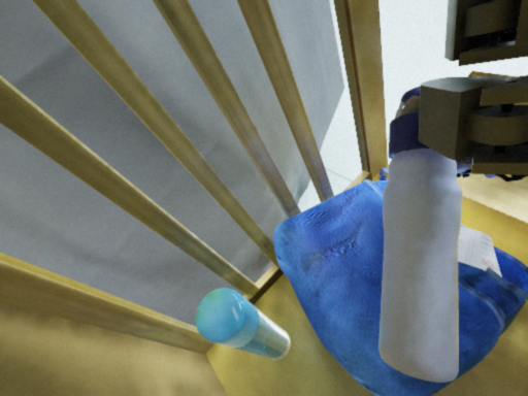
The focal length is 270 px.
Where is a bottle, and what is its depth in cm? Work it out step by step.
Position in the image: (423, 229)
Opposite edges: (418, 378), (423, 148)
Size in the image = √((423 - 418)² + (378 - 148)²) = 230 px
Real size ≈ 10.3 cm
Distance = focal length × real size / size in the image = 270 × 10.3 / 230 = 12.1 cm
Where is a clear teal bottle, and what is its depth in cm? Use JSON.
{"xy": [271, 339], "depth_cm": 25.0}
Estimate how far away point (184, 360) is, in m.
0.283
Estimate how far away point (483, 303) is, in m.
0.195
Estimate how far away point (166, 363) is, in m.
0.254
